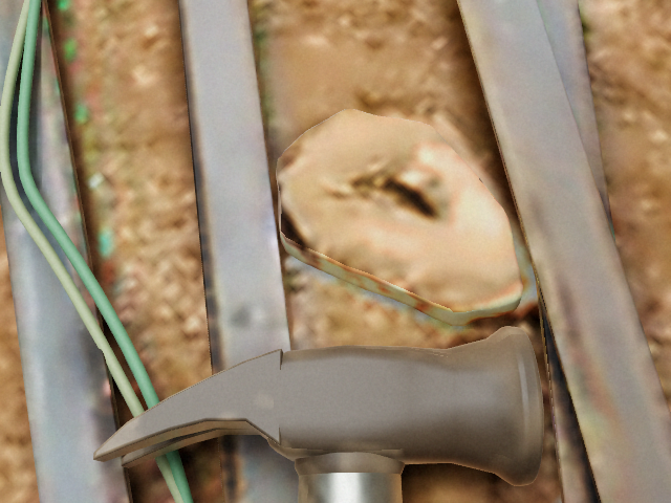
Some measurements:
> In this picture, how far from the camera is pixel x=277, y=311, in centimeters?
About 17.3cm from the camera.
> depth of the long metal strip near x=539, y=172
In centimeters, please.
That's 17.2cm.
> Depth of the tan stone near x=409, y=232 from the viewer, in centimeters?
I'd estimate 17.2cm.
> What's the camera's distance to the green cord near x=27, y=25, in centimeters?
The green cord near x=27, y=25 sits about 19.2cm away.
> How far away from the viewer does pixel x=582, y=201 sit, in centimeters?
16.8cm, roughly.
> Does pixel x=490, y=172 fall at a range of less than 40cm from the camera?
Yes.
